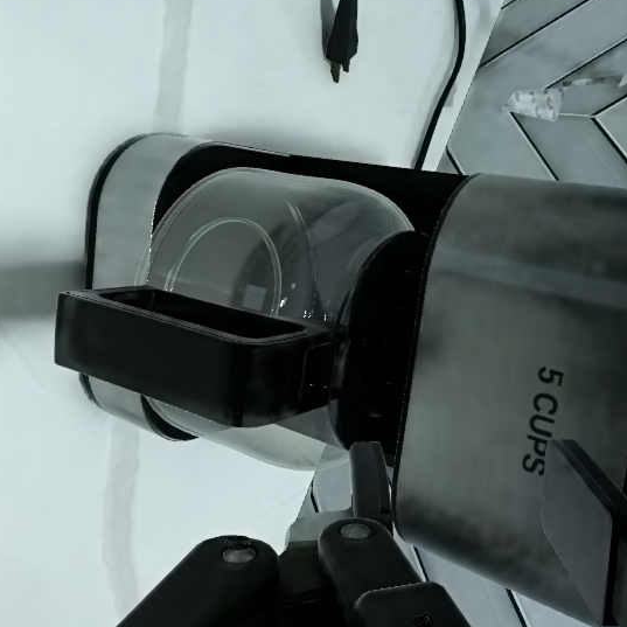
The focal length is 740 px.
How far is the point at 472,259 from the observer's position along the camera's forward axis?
0.758 feet

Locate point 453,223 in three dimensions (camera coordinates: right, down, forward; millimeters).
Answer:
(45, -29, 238)

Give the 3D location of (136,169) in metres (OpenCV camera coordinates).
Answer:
(-0.077, -0.062, 0.324)

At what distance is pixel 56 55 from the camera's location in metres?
0.310

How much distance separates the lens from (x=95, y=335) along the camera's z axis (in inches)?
9.78

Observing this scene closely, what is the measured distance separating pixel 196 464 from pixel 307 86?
0.235 metres

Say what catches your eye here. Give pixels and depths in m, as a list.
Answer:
- glass coffee pot [264, 299]: 0.265 m
- black power cord [346, 43]: 0.443 m

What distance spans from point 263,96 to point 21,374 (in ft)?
0.660

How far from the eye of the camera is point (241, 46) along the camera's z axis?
1.302ft

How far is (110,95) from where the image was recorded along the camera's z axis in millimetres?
336

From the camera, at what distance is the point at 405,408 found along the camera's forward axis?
24.8 centimetres

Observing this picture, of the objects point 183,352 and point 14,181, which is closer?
point 183,352

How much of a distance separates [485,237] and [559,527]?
103mm

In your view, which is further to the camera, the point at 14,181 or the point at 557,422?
the point at 14,181

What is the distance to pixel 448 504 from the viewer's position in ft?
0.791

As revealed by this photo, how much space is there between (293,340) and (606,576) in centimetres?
12.2

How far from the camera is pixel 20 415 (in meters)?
0.332
